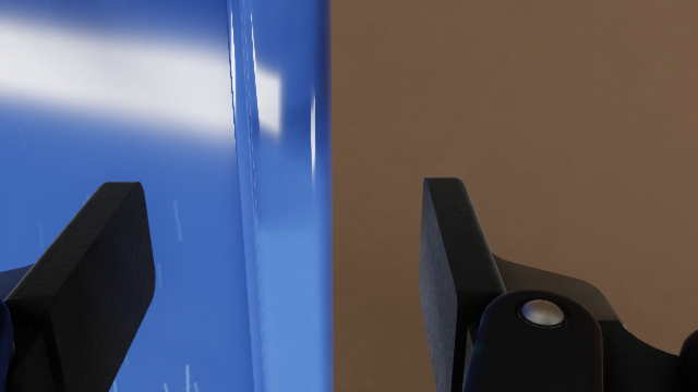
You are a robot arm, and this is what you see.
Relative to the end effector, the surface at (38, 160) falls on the left.
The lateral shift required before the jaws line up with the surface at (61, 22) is 52 mm left.
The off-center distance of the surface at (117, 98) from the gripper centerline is 41 mm left.
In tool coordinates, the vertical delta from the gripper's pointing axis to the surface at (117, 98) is 9 mm up.
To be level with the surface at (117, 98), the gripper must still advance 44 mm.
